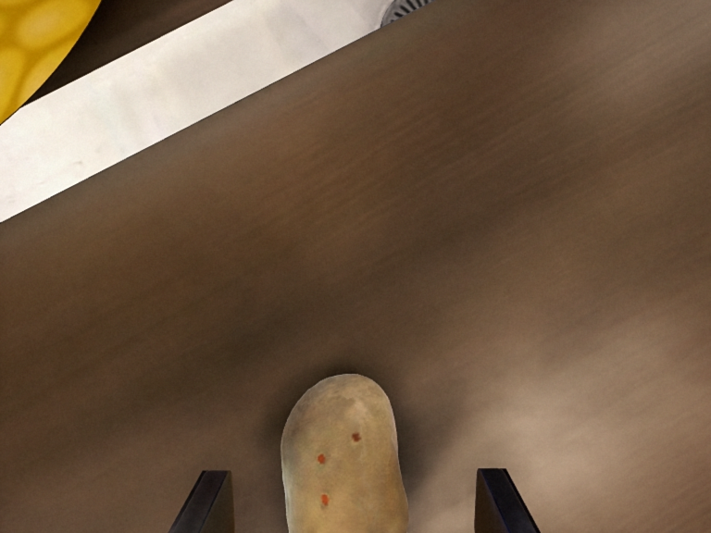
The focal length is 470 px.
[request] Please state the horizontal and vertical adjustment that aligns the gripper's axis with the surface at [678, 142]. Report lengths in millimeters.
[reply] right by 117, up by 102
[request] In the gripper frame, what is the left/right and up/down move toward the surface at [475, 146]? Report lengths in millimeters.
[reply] right by 44, up by 100
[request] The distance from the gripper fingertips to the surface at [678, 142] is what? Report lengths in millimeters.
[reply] 163
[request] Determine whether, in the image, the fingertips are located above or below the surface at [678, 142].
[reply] below
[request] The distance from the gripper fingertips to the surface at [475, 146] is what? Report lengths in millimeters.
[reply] 122
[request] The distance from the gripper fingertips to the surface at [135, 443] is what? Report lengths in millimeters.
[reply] 81
